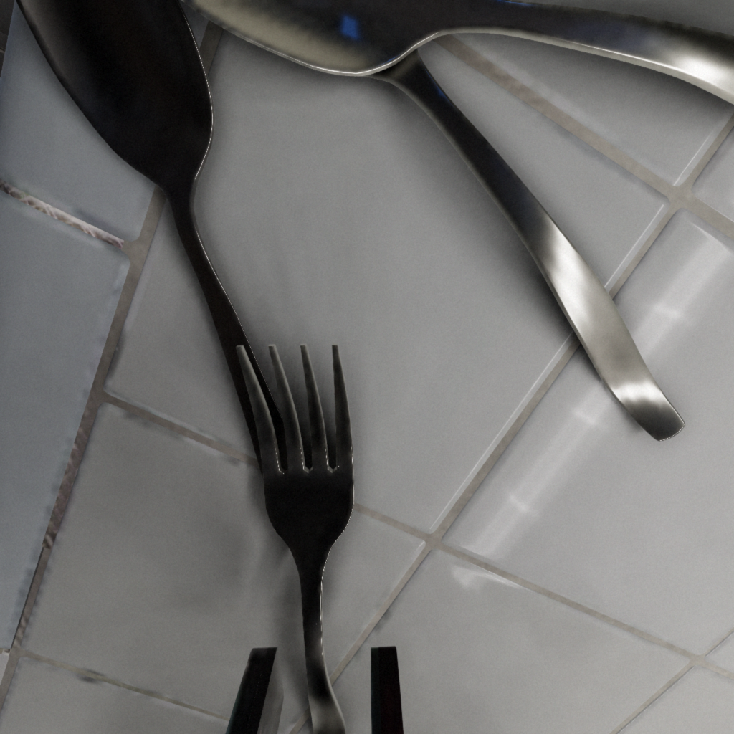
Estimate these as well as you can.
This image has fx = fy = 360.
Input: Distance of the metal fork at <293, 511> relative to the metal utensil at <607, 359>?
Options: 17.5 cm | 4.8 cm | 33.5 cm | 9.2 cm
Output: 9.2 cm
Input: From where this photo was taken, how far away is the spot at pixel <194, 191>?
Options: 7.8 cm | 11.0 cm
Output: 7.8 cm
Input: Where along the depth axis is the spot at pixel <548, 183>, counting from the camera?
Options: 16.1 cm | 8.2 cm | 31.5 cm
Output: 8.2 cm
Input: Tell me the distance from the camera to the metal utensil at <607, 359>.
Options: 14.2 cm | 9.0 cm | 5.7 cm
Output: 9.0 cm
